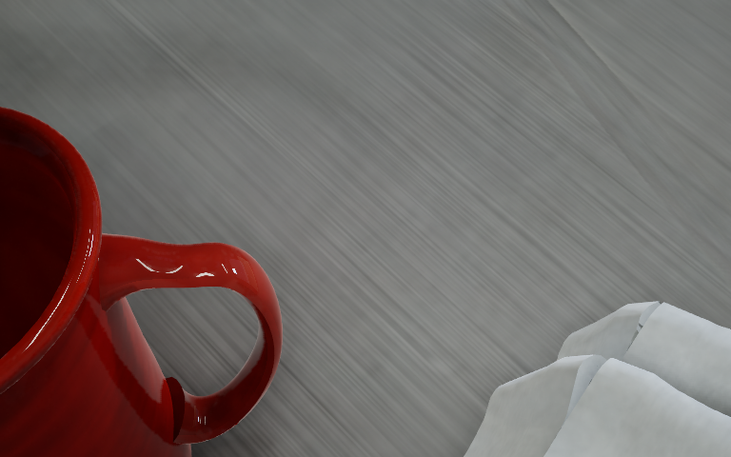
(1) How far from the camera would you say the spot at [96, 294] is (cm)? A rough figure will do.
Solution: The spot at [96, 294] sits about 49 cm away.
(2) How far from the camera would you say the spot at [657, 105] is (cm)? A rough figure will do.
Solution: The spot at [657, 105] sits about 58 cm away.
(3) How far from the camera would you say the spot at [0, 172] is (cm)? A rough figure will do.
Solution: The spot at [0, 172] sits about 52 cm away.
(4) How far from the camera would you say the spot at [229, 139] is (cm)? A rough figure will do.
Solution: The spot at [229, 139] sits about 61 cm away.
